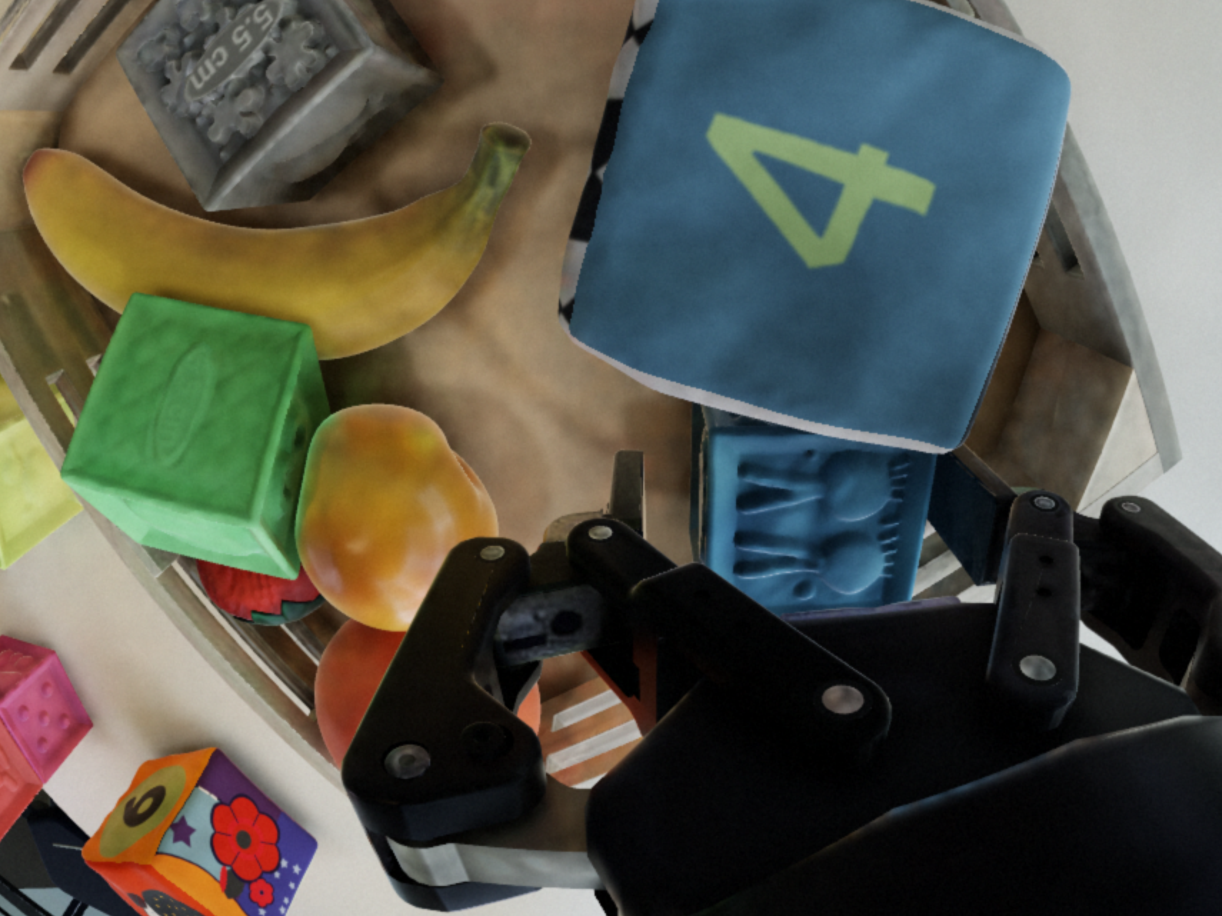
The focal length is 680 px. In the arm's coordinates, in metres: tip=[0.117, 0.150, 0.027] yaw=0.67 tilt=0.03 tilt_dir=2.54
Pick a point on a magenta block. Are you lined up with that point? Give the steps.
Magenta block: at (19, 680)
Going straight down, the gripper lands at: (767, 432)
Error right in the image: about -0.357 m
Error up in the image: about -0.127 m
Image right, in the arm's axes = (cos(yaw), sin(yaw)) = (cos(0.67), sin(0.67)) = (0.784, 0.621)
Image up, in the arm's axes = (-sin(yaw), cos(yaw)) = (-0.621, 0.784)
Move = error right * image right + error up * image up = -0.357 * (0.784, 0.621) + (-0.127) * (-0.621, 0.784) = (-0.201, -0.321) m
Goal = tip + move = (0.117, 0.150) + (-0.201, -0.321) = (-0.084, -0.171) m
Length of the move = sqrt((-0.201)^2 + (-0.321)^2) = 0.379 m
Lined up (within 0.02 m)? 0.379 >= 0.02, so no
